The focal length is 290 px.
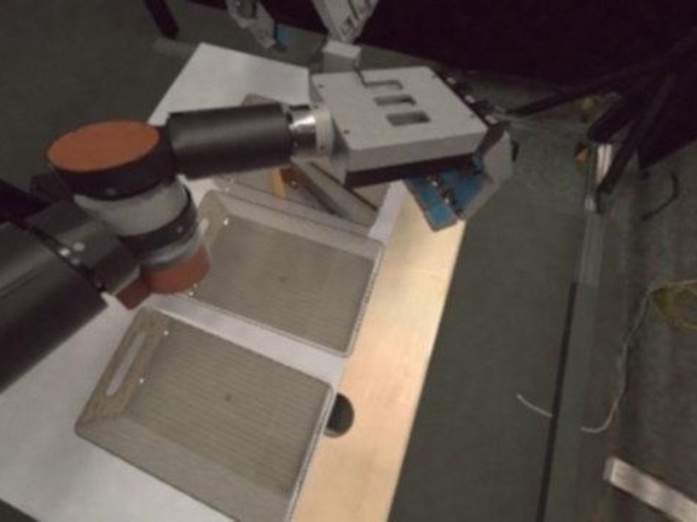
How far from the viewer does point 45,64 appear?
145.1 centimetres

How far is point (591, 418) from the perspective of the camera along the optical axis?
101.5cm

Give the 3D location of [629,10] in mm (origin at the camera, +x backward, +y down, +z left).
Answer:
(-1093, -864, -961)

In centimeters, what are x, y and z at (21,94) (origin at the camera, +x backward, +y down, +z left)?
(-138.7, -85.2, 168.7)

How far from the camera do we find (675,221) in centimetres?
124.0

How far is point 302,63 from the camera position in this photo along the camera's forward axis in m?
1.471

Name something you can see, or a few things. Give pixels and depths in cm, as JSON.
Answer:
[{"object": "clear bin", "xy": [247, 412], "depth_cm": 38.2}]

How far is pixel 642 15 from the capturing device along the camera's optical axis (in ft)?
3.588

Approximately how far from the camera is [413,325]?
45.6 centimetres

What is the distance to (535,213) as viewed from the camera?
1.237m

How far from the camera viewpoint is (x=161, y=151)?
18.2 centimetres

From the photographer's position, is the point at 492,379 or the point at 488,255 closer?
the point at 492,379

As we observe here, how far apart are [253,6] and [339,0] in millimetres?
127

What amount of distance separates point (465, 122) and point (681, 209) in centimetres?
158.6

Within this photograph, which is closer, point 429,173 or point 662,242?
point 429,173

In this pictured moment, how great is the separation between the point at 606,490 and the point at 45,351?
140.1cm

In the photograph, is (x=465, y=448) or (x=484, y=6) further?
(x=484, y=6)

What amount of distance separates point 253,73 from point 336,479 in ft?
2.320
